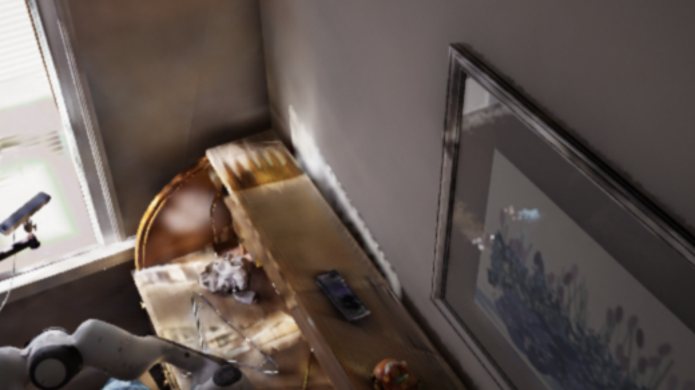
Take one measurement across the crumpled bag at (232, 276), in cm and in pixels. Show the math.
Real size ≈ 13.8 cm
Opposite edges: (225, 295), (240, 256)
Size in pixels = √((240 - 225)² + (295 - 256)²) = 42 px
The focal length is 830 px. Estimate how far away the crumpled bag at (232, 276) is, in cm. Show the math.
Distance from the camera = focal length × real size / size in pixels = 830 × 13.8 / 42 = 272.7 cm
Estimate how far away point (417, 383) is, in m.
1.908
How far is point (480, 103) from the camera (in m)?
1.523
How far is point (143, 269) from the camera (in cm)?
287.4
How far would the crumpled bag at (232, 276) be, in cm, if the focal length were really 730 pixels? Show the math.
Distance from the camera = focal length × real size / size in pixels = 730 × 13.8 / 42 = 239.9 cm
